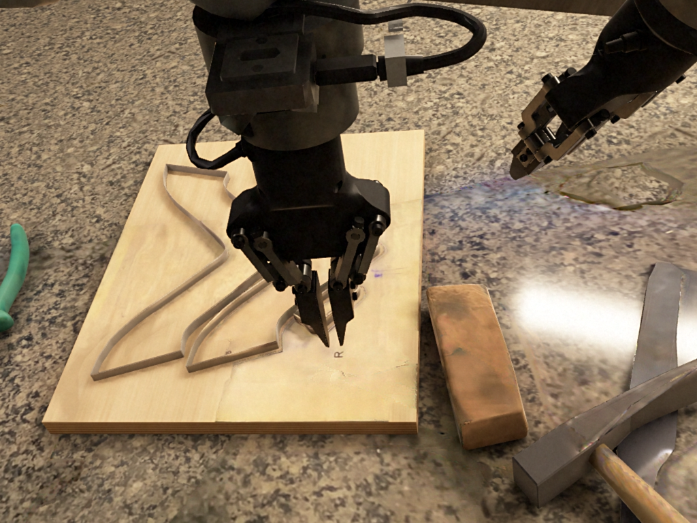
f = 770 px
Which would the camera see as farther away: the green handled pliers at [19, 259] or the flat metal strip at [661, 320]?
the green handled pliers
Which is the more distant of the bent metal strip at [137, 366] and the hammer at [542, 469]?
the bent metal strip
How much farther from the camera is the spot at pixel [188, 462] than the spot at pixel [629, 87]? I need it in mm. Write numbers in words.
one hundred fourteen millimetres
Between the spot at pixel [62, 349] and the spot at pixel [463, 21], which is at greater depth?
the spot at pixel [62, 349]
Relative to the camera, is the spot at pixel [404, 71] nearer than the spot at pixel [189, 483]?
yep
distance camera the brown block at [454, 323]
I need it in mm. Write numbers in words.
five hundred forty-three millimetres
